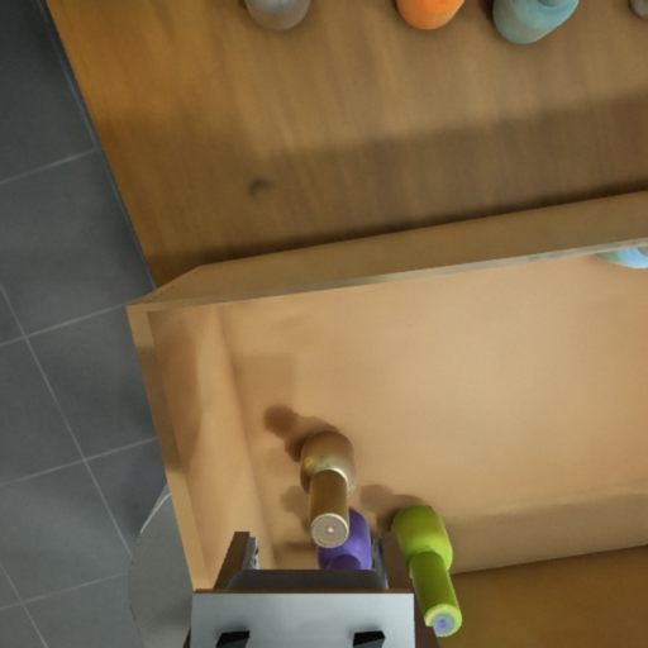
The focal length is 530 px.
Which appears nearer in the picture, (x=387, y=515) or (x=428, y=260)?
(x=428, y=260)

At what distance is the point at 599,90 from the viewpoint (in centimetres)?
27.0

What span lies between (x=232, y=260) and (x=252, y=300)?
0.081 ft

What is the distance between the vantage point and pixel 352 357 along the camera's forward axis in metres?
0.300

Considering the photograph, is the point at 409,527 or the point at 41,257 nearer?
the point at 409,527

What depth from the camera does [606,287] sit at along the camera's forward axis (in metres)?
0.291

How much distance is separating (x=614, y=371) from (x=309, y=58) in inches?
9.33

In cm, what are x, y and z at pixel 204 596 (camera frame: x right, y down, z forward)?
(-1.5, 3.3, 6.5)

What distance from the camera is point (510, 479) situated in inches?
12.53

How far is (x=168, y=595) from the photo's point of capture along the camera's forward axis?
922 mm

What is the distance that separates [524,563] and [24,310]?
44.73 inches

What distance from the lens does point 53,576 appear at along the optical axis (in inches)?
51.49

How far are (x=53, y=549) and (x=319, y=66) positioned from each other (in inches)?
54.63

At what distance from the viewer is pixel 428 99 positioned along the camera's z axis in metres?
0.271

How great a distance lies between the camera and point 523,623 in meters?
0.289

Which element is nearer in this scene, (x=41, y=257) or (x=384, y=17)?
(x=384, y=17)

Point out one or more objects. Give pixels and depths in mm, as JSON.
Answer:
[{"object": "gold nail polish bottle", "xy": [319, 443], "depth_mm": 294}, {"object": "light blue nail polish bottle", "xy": [519, 18], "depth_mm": 238}]

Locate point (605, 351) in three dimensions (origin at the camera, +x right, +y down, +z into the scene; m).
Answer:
(0.158, 0.015, 0.299)
